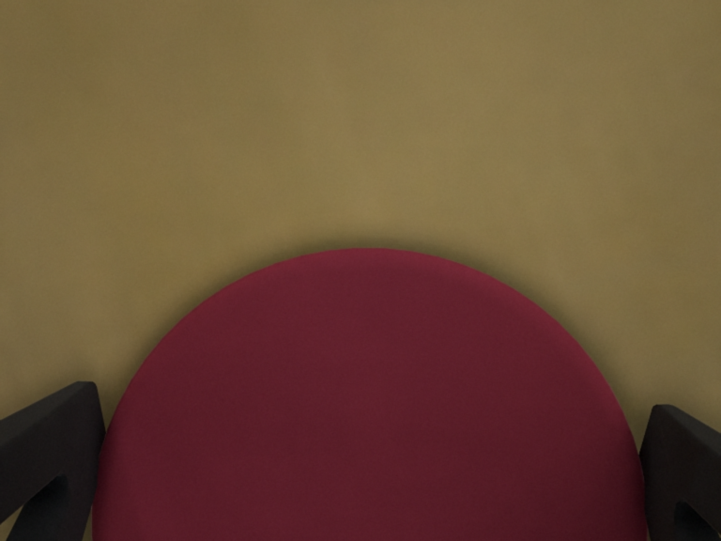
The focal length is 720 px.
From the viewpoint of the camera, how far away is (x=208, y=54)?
0.12 m

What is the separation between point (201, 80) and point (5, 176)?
3.7 centimetres

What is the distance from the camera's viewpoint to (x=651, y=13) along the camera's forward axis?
120 millimetres

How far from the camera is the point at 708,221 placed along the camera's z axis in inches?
4.76

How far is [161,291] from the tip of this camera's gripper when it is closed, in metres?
0.04

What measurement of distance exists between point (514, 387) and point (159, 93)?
0.248 ft

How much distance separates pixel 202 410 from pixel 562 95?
0.08m

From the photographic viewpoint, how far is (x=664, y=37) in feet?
0.39

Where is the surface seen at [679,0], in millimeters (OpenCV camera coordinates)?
(53, -45, 120)

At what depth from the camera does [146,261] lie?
4.80 inches

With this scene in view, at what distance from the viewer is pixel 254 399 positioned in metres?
0.12

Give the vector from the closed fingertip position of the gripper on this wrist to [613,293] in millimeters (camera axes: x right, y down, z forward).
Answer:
(41, -21, 4)

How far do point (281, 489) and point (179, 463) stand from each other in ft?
0.06

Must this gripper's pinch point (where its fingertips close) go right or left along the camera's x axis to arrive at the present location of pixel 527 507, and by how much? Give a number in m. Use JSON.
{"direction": "right", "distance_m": 0.025}

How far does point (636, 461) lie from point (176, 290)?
0.08 m

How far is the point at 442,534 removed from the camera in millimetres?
115

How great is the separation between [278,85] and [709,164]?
73 millimetres

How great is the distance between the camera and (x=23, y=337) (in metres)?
0.12

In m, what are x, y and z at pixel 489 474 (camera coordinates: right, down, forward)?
(0.020, 0.032, 0.115)

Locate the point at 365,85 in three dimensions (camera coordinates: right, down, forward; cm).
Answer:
(0.1, -3.1, 12.1)

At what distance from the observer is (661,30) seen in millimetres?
120

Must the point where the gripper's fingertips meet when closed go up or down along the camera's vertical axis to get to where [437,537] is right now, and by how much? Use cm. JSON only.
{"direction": "down", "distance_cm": 1.8}
